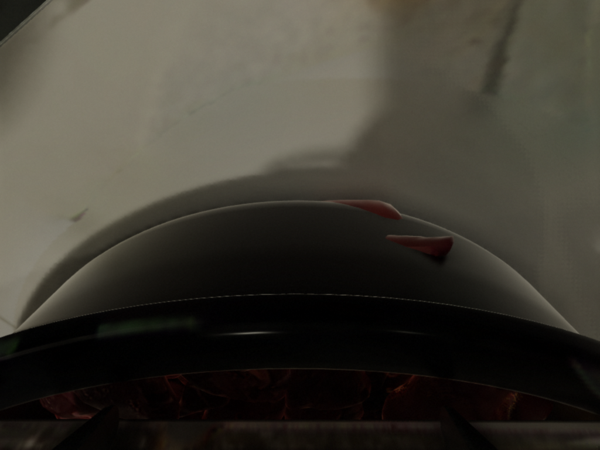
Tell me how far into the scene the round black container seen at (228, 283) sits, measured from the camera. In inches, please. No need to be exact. Roughly 6 in.
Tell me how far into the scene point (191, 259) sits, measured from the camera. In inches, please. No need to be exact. Roughly 7 in.
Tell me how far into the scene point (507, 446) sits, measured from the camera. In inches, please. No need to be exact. Roughly 5 in.
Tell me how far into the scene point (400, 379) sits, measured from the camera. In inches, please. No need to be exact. Roughly 10 in.
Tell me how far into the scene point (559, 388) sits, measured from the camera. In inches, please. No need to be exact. Roughly 5 in.
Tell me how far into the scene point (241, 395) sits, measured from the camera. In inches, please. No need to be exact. Roughly 9 in.
